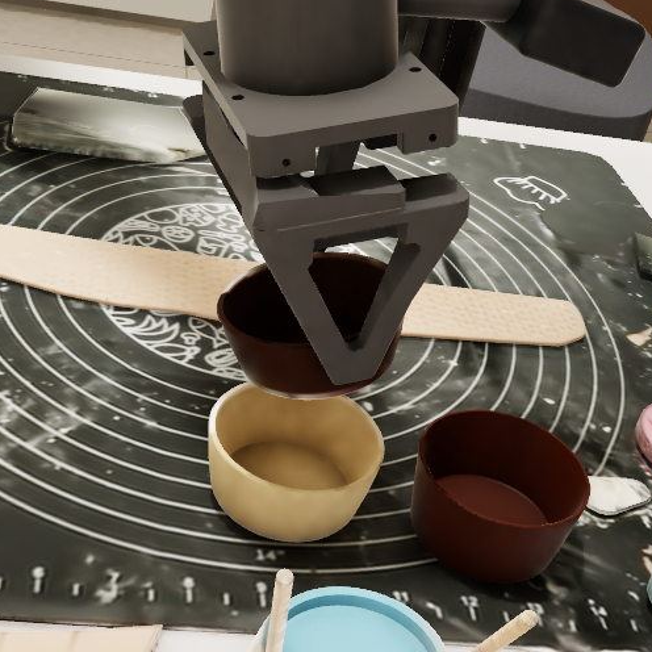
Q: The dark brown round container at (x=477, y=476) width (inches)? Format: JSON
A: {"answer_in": 2.3}
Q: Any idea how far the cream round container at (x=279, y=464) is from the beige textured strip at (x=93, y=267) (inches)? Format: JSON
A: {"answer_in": 5.7}
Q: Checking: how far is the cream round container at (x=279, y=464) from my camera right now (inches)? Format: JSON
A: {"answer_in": 19.6}
